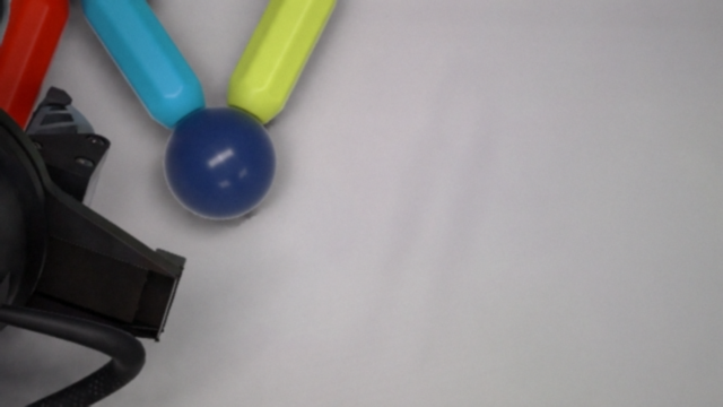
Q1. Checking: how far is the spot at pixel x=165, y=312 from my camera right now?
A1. around 0.700 m

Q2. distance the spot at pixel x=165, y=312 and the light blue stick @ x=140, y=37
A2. around 0.129 m

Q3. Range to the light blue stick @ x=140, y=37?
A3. around 0.800 m

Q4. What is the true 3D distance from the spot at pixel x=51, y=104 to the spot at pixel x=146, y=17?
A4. around 0.048 m

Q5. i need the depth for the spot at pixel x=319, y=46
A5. around 0.830 m

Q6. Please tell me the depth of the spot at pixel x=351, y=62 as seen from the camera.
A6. around 0.830 m

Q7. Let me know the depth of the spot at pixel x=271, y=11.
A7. around 0.807 m

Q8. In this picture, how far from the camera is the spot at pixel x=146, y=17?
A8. around 0.803 m

